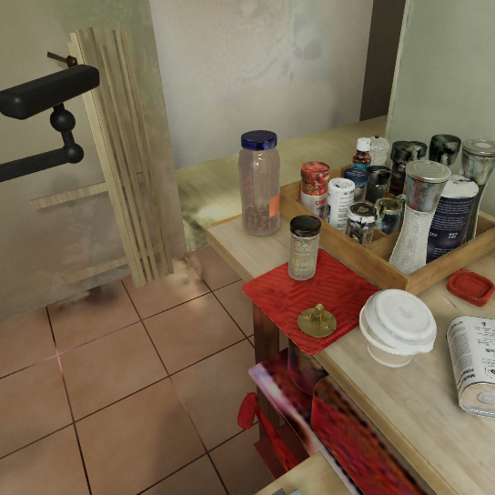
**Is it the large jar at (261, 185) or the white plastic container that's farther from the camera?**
The large jar.

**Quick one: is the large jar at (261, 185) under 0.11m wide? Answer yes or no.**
Yes.

